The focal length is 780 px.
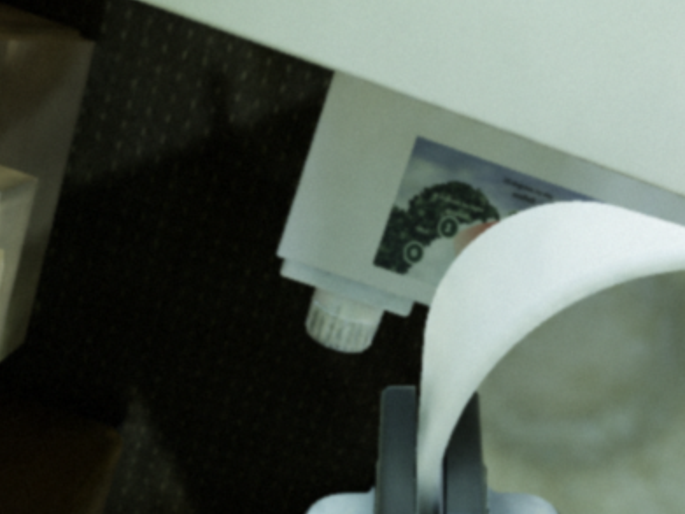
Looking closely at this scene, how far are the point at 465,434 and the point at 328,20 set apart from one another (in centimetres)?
15.0

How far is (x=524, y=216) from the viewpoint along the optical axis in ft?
0.642

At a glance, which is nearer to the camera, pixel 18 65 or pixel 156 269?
pixel 18 65

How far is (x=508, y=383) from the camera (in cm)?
22.4

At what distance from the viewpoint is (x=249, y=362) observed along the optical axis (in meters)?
1.106

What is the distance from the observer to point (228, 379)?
1.115 metres

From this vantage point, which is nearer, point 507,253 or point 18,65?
point 507,253

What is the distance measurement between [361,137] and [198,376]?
76.5cm

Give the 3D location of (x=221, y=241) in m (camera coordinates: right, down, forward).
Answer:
(-0.159, -0.021, 1.062)

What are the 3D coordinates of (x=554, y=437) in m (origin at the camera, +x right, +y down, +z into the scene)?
(0.062, 0.053, 0.225)

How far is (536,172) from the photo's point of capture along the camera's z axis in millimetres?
416

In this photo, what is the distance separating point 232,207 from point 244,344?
0.192 m

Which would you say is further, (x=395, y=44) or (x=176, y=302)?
(x=176, y=302)

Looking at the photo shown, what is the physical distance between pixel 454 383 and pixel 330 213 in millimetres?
306

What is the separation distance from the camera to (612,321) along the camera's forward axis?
0.218 meters

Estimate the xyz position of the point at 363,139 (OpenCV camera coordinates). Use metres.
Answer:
(0.012, -0.062, 0.417)

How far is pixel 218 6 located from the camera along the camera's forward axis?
244mm

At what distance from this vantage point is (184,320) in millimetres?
1096

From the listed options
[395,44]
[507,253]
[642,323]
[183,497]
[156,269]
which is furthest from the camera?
[183,497]

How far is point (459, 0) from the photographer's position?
0.239 metres

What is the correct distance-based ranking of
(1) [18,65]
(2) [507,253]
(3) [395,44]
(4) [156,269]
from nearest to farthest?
(2) [507,253]
(3) [395,44]
(1) [18,65]
(4) [156,269]

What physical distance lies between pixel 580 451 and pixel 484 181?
8.63 inches

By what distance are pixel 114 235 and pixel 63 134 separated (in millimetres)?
188
